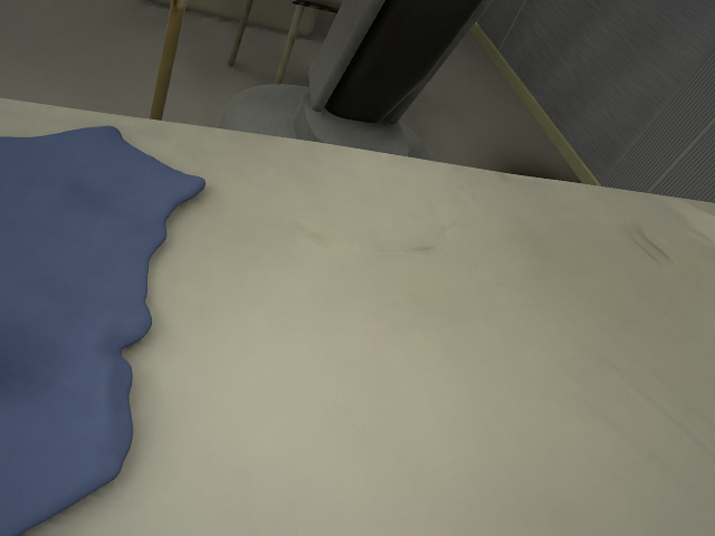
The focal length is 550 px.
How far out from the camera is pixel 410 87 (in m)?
1.102

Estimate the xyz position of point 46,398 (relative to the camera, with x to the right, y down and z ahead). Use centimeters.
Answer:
(-24.3, 10.2, 42.4)

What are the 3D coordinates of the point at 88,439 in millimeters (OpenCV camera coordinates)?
(-200, 128, 405)

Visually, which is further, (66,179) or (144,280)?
(66,179)

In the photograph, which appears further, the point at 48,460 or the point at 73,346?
the point at 73,346

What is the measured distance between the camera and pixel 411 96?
3.896 feet

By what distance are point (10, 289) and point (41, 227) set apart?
7.9 cm

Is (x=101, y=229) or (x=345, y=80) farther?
(x=345, y=80)

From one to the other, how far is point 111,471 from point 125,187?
32.3 centimetres

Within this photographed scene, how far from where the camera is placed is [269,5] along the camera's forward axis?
208.6 centimetres

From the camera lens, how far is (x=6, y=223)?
0.516m

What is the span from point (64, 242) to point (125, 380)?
167 mm

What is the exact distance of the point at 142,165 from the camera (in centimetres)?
63.6

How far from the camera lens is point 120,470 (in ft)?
1.351

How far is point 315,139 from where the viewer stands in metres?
1.148

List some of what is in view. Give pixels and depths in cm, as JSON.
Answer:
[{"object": "standard lamp", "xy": [160, 91], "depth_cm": 85.3}]

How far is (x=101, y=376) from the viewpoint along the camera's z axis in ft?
1.423
